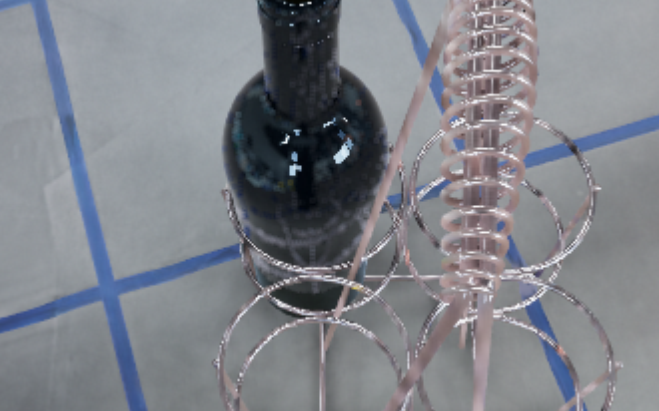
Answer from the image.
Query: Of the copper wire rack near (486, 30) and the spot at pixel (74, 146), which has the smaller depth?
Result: The copper wire rack near (486, 30)
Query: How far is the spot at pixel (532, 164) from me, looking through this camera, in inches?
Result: Approx. 21.0 in
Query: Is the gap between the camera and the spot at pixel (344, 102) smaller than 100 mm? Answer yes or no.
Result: No
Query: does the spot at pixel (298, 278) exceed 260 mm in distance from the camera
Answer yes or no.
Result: Yes
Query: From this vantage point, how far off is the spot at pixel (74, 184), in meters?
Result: Approx. 0.536 m
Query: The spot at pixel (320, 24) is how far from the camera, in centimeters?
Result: Approx. 27.5 cm
